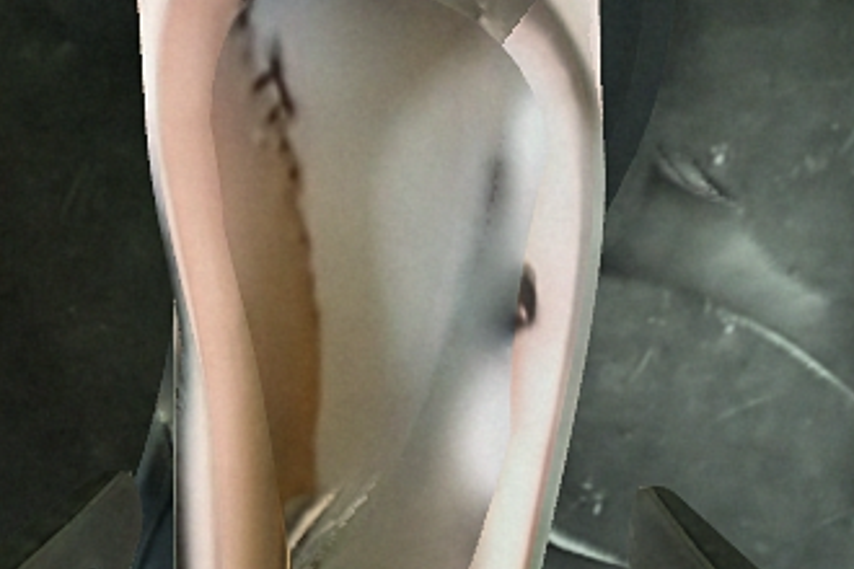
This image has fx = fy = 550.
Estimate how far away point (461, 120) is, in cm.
11.5
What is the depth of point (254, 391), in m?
0.117
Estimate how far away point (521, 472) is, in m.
0.110
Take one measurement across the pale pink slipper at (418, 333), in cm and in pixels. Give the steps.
Physical size ≈ 6.9 cm
Endpoints: (173, 342), (589, 327)
Apparent size = √((589 - 173)² + (342 - 327)²) = 416 px
